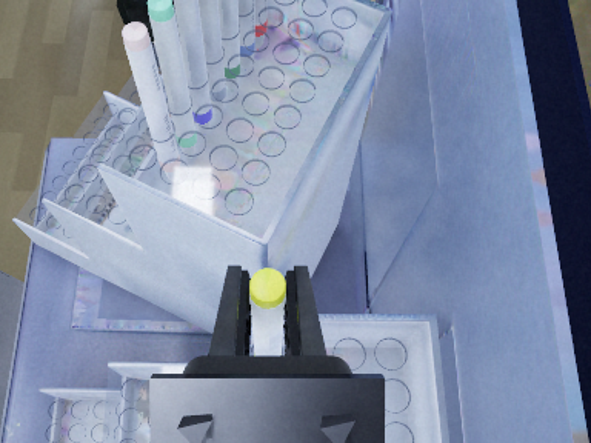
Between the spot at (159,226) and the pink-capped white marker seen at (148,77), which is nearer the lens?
the pink-capped white marker seen at (148,77)
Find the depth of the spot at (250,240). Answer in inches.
11.1 inches
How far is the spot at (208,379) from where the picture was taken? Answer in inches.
2.8 inches
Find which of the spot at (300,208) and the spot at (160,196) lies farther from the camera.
the spot at (300,208)
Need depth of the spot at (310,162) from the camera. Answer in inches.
11.7 inches
